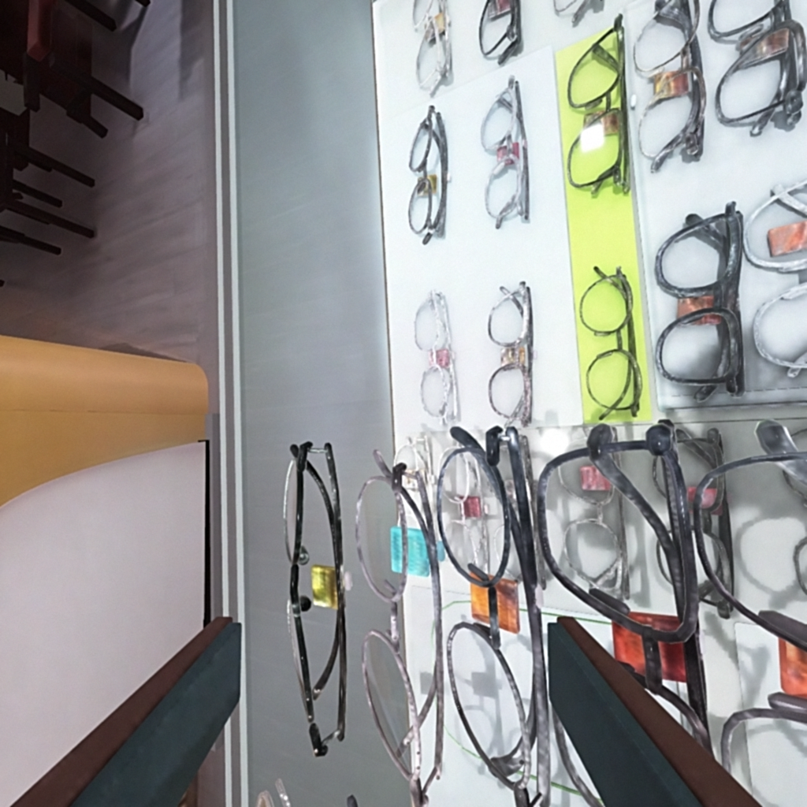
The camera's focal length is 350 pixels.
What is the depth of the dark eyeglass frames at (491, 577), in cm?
13.3
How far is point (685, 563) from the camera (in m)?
0.110
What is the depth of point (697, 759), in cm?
5.3
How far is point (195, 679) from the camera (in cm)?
7.1
